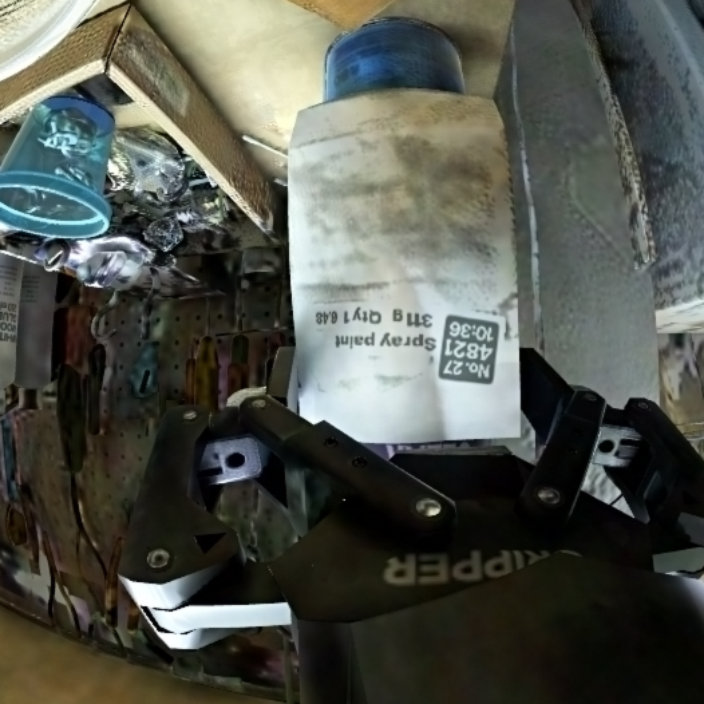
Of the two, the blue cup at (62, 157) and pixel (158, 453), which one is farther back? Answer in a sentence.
Of the two, the blue cup at (62, 157) and pixel (158, 453), the farther is the blue cup at (62, 157).
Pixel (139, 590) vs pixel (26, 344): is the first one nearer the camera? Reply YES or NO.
YES
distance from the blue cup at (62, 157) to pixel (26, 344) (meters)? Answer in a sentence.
The 3D distance between the blue cup at (62, 157) and pixel (26, 344) comes to 0.296 metres.
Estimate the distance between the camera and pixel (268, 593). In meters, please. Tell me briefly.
Pixel (268, 593) appears at a camera distance of 0.068 metres.
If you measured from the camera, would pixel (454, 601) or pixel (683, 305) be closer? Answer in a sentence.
Pixel (454, 601) and pixel (683, 305) differ in depth, and the closer of them is pixel (454, 601).
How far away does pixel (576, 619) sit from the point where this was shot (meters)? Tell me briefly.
Pixel (576, 619) sits 0.035 metres from the camera.
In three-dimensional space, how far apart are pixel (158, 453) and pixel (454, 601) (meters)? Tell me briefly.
The straight-line distance between pixel (158, 453) and pixel (454, 601) is 0.075 metres.
